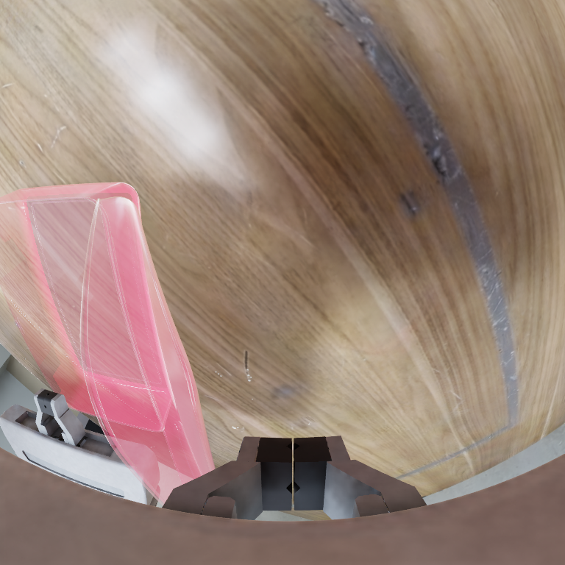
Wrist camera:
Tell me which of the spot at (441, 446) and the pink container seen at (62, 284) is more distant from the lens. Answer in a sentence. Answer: The spot at (441, 446) is farther.
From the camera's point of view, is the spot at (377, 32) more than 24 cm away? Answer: no
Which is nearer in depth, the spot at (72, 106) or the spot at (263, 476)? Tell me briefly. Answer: Closer: the spot at (263, 476)
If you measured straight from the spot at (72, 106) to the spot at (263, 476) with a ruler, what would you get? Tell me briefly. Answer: approx 21.1 cm
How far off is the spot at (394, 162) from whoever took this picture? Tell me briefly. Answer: Depth: 14.7 cm.
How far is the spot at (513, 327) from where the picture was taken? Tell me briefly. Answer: About 21.1 cm.
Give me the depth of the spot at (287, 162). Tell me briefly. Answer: About 14.9 cm from the camera.
